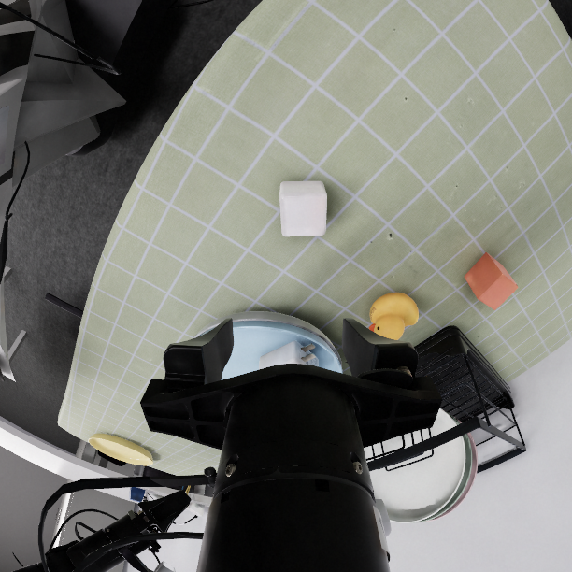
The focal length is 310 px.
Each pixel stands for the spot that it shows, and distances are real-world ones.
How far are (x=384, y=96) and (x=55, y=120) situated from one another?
0.52 metres

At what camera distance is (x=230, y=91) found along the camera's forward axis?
7.10 inches

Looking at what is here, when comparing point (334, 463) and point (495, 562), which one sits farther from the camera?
point (495, 562)

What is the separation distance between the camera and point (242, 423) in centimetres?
10.3

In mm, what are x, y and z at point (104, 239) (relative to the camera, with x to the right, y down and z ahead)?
(-733, -188, 1086)

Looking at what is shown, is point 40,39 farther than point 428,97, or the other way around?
point 40,39

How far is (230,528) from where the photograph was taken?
6.2 cm

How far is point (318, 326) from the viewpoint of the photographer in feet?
1.08

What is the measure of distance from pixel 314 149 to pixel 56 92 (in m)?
0.49

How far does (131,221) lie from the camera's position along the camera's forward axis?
0.25m

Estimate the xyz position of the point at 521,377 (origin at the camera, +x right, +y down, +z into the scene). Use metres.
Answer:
(0.436, 0.167, 0.435)

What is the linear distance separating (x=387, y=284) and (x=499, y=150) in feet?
0.54

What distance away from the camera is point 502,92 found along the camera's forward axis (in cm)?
16.4

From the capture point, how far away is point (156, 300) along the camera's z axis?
1.014 ft

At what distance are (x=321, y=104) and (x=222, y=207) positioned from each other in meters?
0.11

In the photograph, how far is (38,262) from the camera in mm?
1155

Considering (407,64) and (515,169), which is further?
(515,169)
